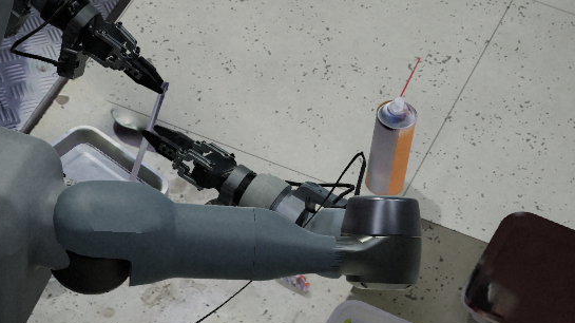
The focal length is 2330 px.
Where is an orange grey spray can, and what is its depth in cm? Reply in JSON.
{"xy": [395, 114], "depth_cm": 372.9}
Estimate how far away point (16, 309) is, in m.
2.77
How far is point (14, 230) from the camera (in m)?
2.69
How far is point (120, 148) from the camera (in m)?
3.83
